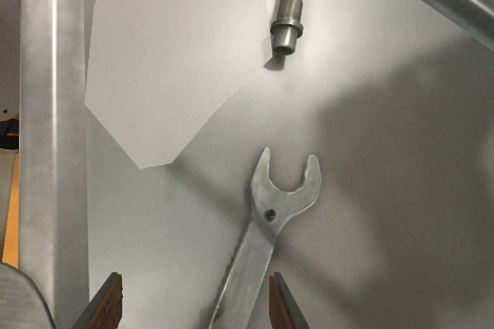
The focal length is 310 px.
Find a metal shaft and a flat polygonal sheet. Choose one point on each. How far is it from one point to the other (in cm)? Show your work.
Metal shaft: at (290, 4), depth ≈ 27.6 cm
Flat polygonal sheet: at (173, 11), depth ≈ 29.3 cm
Difference across the image ≈ 10.7 cm
Depth difference = 29.3 - 27.6 = 1.7 cm
Distance = √(difference across the image² + depth difference²) = √(10.7² + 1.7²) = 10.8 cm
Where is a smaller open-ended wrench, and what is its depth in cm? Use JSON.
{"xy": [228, 315], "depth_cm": 24.9}
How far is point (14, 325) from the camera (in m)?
0.23
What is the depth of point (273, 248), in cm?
26.3
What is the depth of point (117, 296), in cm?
16.7
